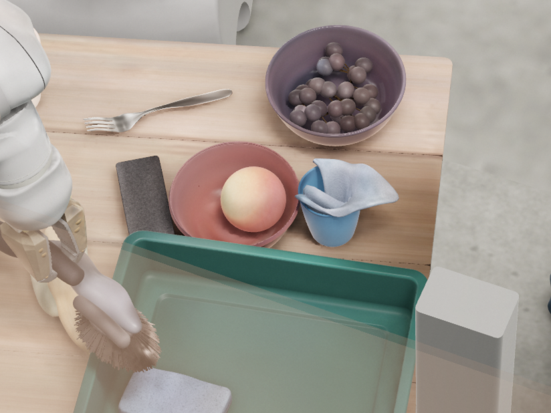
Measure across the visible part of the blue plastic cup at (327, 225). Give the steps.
Actual span ≈ 5.6 cm
Edge pixels: (307, 222), (355, 229)
Span in pixels = √((355 - 307)² + (229 - 222)²) = 49 px
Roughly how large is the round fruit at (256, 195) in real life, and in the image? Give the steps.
Actual span ≈ 7.3 cm
Edge pixels: (230, 222), (276, 176)
Span in pixels = √((276 - 230)² + (222 - 176)²) = 65 px
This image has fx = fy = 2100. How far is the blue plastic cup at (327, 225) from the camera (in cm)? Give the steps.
Depth = focal length × actual span / span in pixels = 2100 × 5.6 / 49 = 240.0 cm
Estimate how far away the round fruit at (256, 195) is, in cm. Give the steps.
Depth = focal length × actual span / span in pixels = 2100 × 7.3 / 65 = 235.8 cm
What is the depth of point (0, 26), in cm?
198.5
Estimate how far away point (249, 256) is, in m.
2.29
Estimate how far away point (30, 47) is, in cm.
198.5
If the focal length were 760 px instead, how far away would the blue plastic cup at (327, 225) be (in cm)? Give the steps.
Depth = focal length × actual span / span in pixels = 760 × 5.6 / 49 = 86.9 cm
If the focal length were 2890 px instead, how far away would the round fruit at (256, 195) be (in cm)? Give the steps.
Depth = focal length × actual span / span in pixels = 2890 × 7.3 / 65 = 324.6 cm
